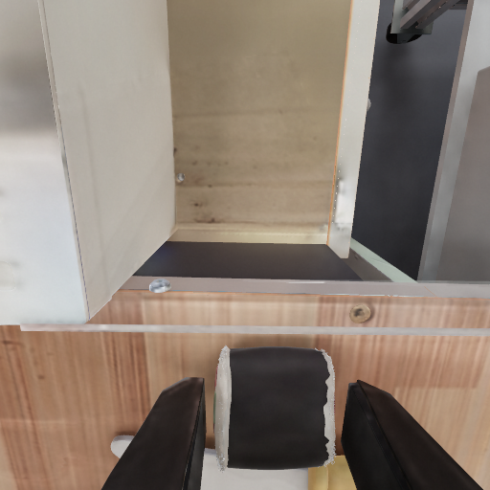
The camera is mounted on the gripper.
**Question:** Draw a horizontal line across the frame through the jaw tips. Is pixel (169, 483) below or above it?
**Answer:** below

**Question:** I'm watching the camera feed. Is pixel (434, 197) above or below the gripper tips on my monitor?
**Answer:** above

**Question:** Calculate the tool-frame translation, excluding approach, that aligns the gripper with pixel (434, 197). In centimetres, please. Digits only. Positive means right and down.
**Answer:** [27.3, -2.3]

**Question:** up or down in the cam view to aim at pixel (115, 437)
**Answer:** down

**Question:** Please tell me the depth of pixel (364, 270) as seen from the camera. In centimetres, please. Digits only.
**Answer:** 16.8

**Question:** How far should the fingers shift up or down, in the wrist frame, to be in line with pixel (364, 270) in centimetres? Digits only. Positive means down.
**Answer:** -1.0

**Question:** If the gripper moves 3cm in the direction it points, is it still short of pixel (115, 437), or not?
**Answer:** no

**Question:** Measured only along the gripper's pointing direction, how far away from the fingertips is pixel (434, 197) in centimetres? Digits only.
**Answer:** 35.4

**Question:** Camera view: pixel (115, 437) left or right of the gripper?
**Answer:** left

